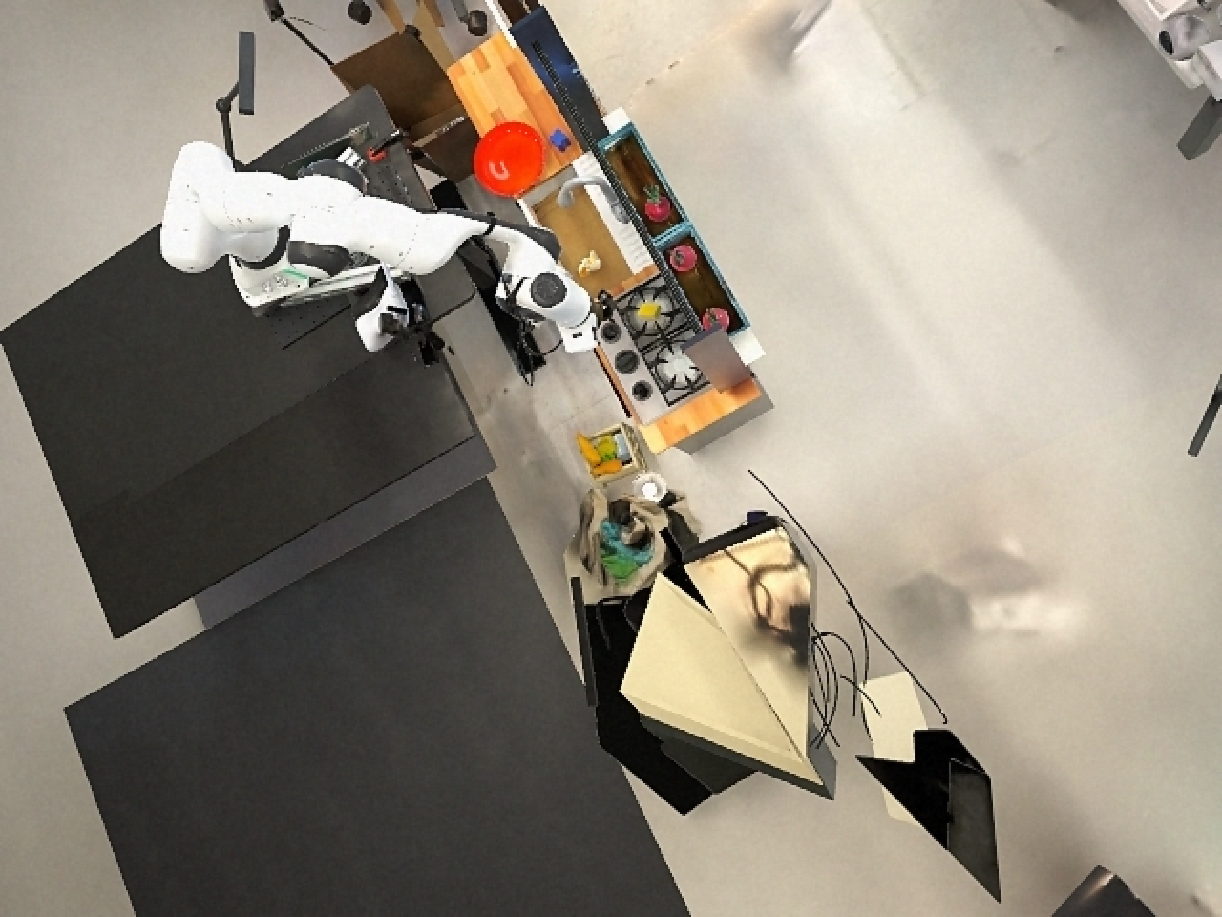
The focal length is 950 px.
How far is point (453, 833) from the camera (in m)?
2.788
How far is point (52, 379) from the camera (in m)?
2.433
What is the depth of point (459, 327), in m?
2.930
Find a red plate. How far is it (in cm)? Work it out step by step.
Pixel: (524, 159)
Endpoints: (483, 185), (536, 131)
Span in the image = sqrt((536 - 483)**2 + (185 - 131)**2) = 76 px
Actual span ~ 18.1 cm
Depth = focal length * actual span / span in the image = 950 * 18.1 / 76 = 226.2 cm
